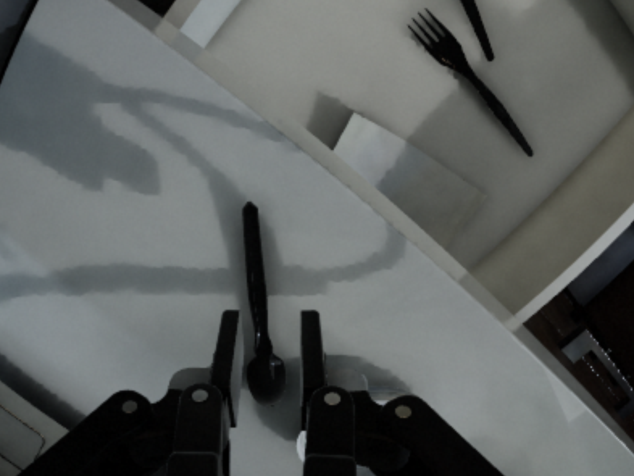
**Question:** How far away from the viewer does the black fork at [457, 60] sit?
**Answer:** It's roughly 28.5 centimetres from the lens.

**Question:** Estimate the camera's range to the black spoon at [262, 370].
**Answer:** Close to 22.1 centimetres.

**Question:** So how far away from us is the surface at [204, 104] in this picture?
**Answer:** The camera is 16.8 centimetres from the surface at [204, 104].

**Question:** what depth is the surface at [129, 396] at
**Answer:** About 10.3 centimetres from the camera.

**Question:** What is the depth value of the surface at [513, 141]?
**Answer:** It's roughly 31.6 centimetres from the lens.

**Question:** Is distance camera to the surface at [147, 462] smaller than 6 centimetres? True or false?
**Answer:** False

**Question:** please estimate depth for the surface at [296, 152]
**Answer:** 17.7 centimetres or so.

